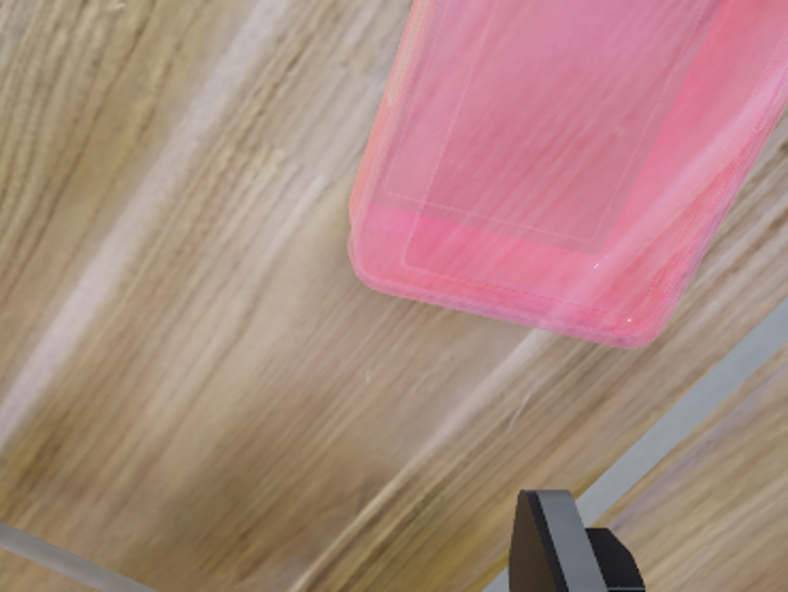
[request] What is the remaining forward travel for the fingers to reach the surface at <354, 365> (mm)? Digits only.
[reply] 221
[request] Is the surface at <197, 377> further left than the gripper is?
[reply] yes
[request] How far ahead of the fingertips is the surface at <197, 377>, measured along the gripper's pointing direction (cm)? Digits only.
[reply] 22.2
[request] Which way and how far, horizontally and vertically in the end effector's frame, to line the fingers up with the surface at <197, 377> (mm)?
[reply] left: 34, then down: 145
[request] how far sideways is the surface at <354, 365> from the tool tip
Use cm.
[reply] right: 3.6
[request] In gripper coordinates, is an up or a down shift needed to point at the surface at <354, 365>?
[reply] down
